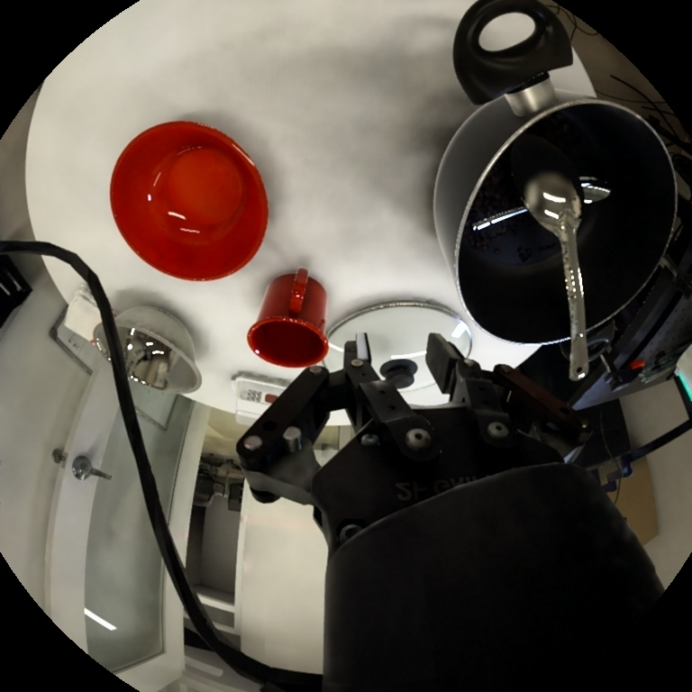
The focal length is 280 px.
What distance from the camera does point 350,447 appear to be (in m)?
0.08

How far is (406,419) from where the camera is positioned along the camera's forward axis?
3.07 inches

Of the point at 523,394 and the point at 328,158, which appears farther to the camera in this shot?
the point at 328,158

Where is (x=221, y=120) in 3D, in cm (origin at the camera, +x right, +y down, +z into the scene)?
(-11.0, -20.0, 17.0)

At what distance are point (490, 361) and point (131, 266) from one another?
2.006ft

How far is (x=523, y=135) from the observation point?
158 millimetres

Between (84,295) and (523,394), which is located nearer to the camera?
(523,394)

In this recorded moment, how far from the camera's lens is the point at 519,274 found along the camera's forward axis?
29.3 cm

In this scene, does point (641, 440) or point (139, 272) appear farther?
point (641, 440)

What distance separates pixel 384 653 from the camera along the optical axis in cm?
2.0

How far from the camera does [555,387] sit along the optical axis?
3.794 feet

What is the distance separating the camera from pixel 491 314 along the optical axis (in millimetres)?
261

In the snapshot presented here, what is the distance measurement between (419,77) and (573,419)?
0.26 meters

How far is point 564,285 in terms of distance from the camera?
10.41 inches

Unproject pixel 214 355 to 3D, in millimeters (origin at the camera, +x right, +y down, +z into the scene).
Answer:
(-238, 17, 465)

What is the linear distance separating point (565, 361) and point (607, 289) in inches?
55.49

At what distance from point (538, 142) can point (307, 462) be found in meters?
0.29
